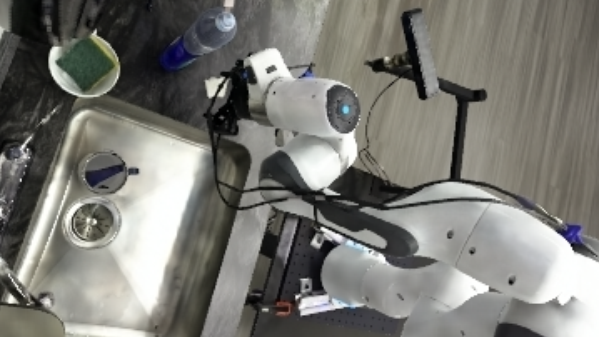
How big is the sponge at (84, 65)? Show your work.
Real span ≈ 8.4 cm
Opposite edges: (72, 77), (104, 46)
Span in the image = √((104 - 72)² + (77 - 46)²) = 45 px
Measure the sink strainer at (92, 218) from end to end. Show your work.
Real span ≈ 8.3 cm
Opposite edges: (92, 203), (92, 240)
Span in the image = 240 - 203 = 37 px
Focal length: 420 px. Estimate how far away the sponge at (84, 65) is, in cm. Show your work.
Depth = focal length · real span / span in the image = 420 · 8.4 / 45 = 78.4 cm
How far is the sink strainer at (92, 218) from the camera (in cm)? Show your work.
Depth = focal length · real span / span in the image = 420 · 8.3 / 37 = 94.2 cm
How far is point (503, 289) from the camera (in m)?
0.51
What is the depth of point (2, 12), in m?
0.41
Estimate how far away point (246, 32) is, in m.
0.98
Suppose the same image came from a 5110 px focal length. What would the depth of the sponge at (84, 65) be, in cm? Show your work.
Depth = focal length · real span / span in the image = 5110 · 8.4 / 45 = 953.9 cm
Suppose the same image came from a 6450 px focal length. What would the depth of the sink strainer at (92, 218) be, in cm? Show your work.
Depth = focal length · real span / span in the image = 6450 · 8.3 / 37 = 1446.9 cm
